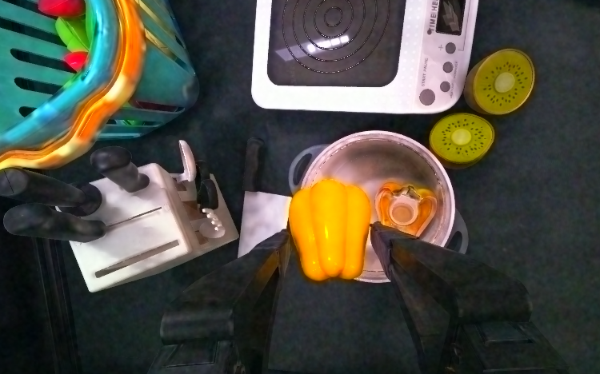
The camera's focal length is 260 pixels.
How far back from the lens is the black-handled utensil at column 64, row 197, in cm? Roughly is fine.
16 cm or so.
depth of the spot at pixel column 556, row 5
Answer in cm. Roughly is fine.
20 cm, roughly.
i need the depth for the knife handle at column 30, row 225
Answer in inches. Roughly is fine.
The camera is 5 in from the knife handle at column 30, row 225.
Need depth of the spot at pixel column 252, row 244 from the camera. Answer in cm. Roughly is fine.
The camera is 28 cm from the spot at pixel column 252, row 244.
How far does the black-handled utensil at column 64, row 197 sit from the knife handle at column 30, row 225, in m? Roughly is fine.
Looks like 0.03 m.
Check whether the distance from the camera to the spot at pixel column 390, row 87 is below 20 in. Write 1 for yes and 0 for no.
1
